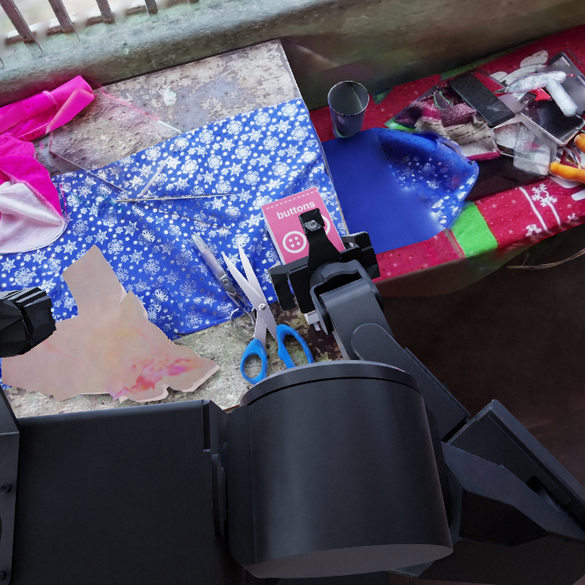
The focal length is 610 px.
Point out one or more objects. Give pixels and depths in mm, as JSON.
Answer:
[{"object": "grey metal cup", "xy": [351, 119], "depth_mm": 1127}, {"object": "blue handled scissors", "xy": [260, 334], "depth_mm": 896}, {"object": "flat beige material", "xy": [111, 346], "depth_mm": 878}, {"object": "bright pink garment", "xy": [11, 162], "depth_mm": 982}, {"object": "black phone", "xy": [493, 112], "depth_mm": 1197}]

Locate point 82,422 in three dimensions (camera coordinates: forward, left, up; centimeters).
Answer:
(34.2, 11.7, -7.2)

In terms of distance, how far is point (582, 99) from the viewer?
1206 millimetres

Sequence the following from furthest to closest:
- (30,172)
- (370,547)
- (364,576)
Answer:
(364,576) > (30,172) > (370,547)

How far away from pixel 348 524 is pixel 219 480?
0.07 m

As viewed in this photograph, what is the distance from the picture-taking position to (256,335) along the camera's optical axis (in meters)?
0.90

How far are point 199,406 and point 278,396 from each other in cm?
4.7

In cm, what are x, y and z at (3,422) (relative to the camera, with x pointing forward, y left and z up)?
(33.5, 15.7, -7.1)

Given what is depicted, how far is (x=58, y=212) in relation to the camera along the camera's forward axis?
0.97 metres

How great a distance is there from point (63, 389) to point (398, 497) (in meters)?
0.68

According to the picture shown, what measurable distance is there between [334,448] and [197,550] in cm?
8.8

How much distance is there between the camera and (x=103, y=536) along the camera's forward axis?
0.32m

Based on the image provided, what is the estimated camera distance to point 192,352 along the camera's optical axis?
87.5 centimetres

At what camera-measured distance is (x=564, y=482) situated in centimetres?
59.3

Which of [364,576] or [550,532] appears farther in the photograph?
[364,576]

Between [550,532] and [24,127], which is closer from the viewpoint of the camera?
[550,532]

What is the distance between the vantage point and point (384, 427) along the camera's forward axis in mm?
343

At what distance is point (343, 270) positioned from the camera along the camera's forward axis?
2.471 ft
